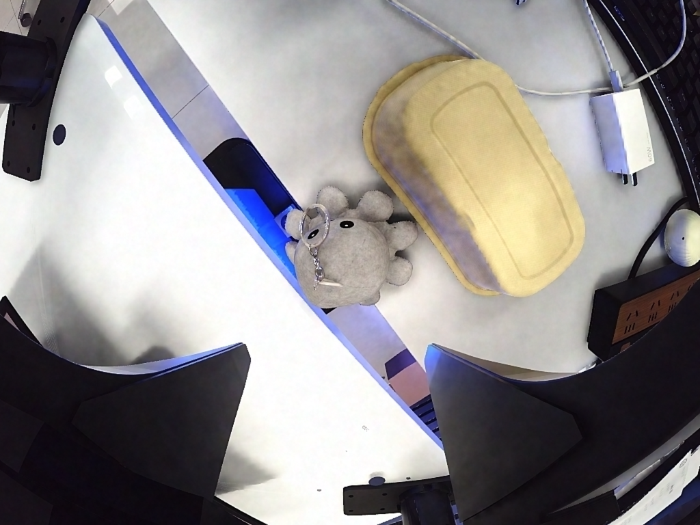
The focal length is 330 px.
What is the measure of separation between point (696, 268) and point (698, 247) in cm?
5.2

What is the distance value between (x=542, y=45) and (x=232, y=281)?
30.8 cm

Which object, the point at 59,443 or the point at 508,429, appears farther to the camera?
the point at 508,429

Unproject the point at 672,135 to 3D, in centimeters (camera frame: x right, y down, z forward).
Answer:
(31.7, -12.4, 18.8)

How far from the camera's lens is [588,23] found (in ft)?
0.57

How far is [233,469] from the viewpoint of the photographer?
30.0cm

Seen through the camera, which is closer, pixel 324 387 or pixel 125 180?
pixel 125 180

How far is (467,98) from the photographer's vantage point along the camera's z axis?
0.16 m

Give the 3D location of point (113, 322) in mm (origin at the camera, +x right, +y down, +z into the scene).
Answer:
(-216, 55, 239)

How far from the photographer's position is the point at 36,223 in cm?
20.5

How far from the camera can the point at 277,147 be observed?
208mm

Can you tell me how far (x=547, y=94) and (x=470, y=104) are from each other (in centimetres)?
10.1

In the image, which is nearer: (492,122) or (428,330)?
(492,122)

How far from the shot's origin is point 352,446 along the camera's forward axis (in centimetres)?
29.5

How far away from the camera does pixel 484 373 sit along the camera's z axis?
7.3 cm

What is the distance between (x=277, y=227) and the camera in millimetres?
792

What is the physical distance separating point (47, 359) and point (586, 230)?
0.33 metres

